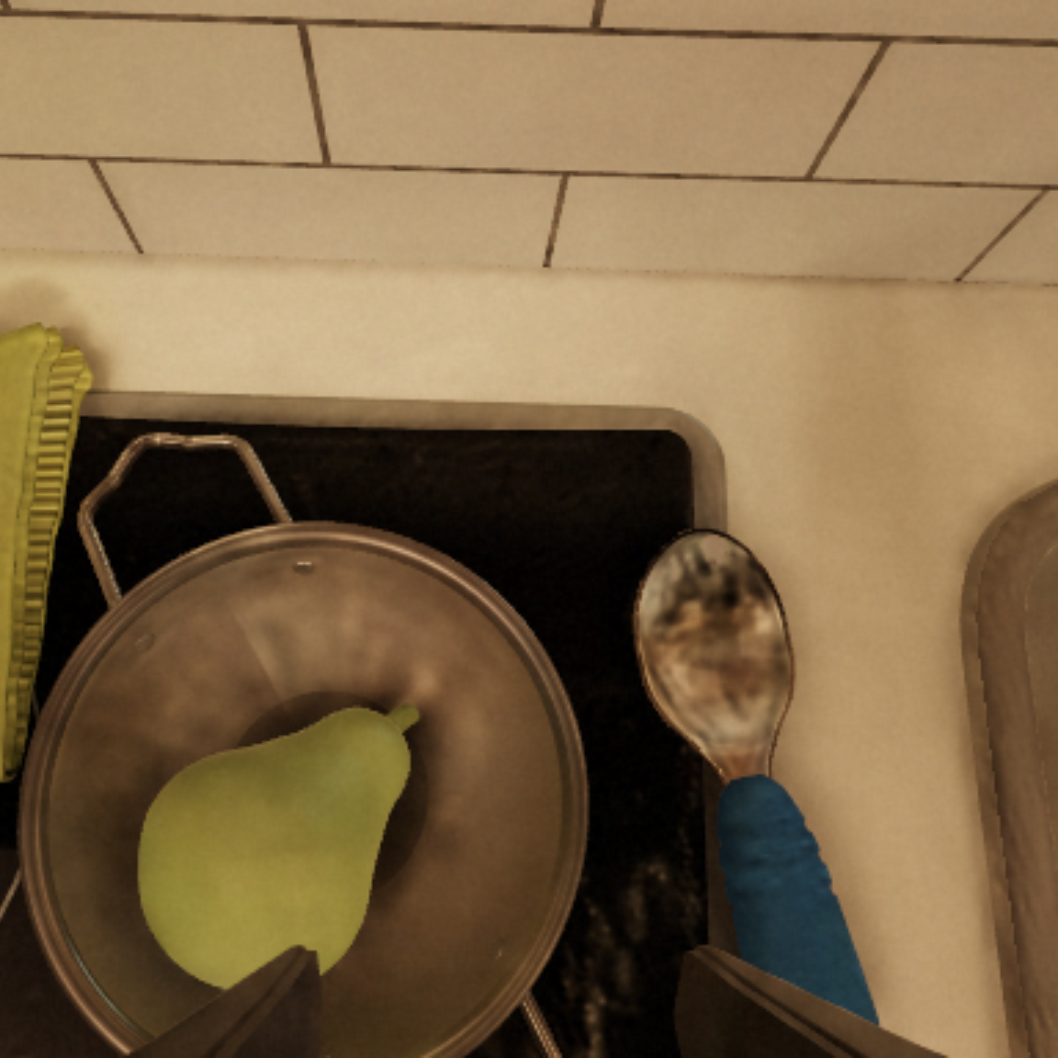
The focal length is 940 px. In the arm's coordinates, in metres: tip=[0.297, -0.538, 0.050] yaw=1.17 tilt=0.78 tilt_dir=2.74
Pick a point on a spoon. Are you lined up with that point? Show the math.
Spoon: pixel (745, 651)
Where the gripper would land if lowered straight down: (475, 904)
Gap right in the image ≈ 0.056 m
Gap up in the image ≈ 0.048 m
Image right, in the arm's axes = (cos(yaw), sin(yaw)) = (cos(1.17), sin(1.17)) = (0.390, 0.921)
Image up, in the arm's axes = (-sin(yaw), cos(yaw)) = (-0.921, 0.390)
Move = gap right * image right + gap up * image up = 0.056 * (0.390, 0.921) + 0.048 * (-0.921, 0.390) = (-0.022, 0.070) m
Goal = tip + move = (0.297, -0.538) + (-0.022, 0.070) = (0.275, -0.468) m
Length of the move = sqrt((-0.022)^2 + 0.070^2) = 0.073 m
Lined up (within 0.02 m)? 0.073 >= 0.02, so no
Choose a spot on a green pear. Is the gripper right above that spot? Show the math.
Green pear: pixel (282, 814)
Where the gripper would land if lowered straight down: (475, 904)
Gap right in the image ≈ -0.032 m
Gap up in the image ≈ 0.016 m
Image right, in the arm's axes = (cos(yaw), sin(yaw)) = (cos(1.17), sin(1.17)) = (0.390, 0.921)
Image up, in the arm's axes = (-sin(yaw), cos(yaw)) = (-0.921, 0.390)
Move = gap right * image right + gap up * image up = -0.032 * (0.390, 0.921) + 0.016 * (-0.921, 0.390) = (-0.027, -0.023) m
Goal = tip + move = (0.297, -0.538) + (-0.027, -0.023) = (0.270, -0.561) m
Length of the move = sqrt((-0.027)^2 + (-0.023)^2) = 0.035 m
Lined up (within 0.02 m)? 0.035 >= 0.02, so no
